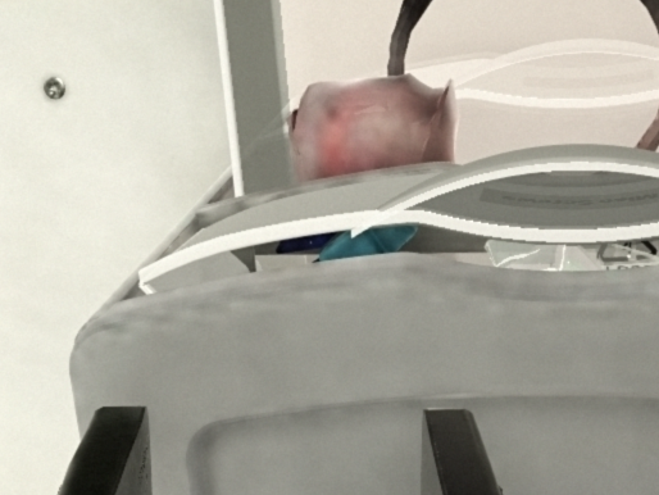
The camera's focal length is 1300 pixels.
- the spot at x=171, y=377 z-depth: 9.1 inches
- straight-line distance the spot at x=133, y=371 to the spot at x=171, y=377: 0.3 inches
- measured depth of the spot at x=104, y=109: 16.0 inches
- estimated depth of the spot at x=62, y=142: 16.2 inches
- the spot at x=351, y=276 ↔ the spot at x=62, y=142 distance: 8.5 inches
- camera-to-spot at x=387, y=95 distance: 11.3 inches
- the spot at x=646, y=322 distance from lens: 8.3 inches
- viewer distance to the spot at x=351, y=276: 8.7 inches
